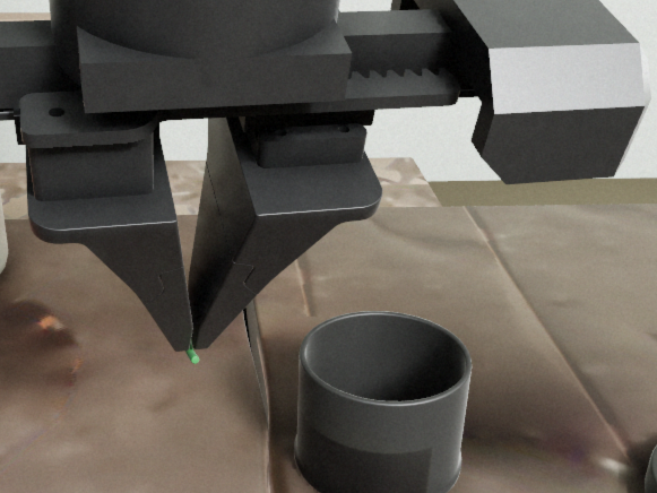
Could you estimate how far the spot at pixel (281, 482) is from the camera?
~0.308 m.

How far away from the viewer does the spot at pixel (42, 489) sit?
~0.301 m.

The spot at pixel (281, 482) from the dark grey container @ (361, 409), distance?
~0.049 m.

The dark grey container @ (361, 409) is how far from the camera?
~0.280 m.

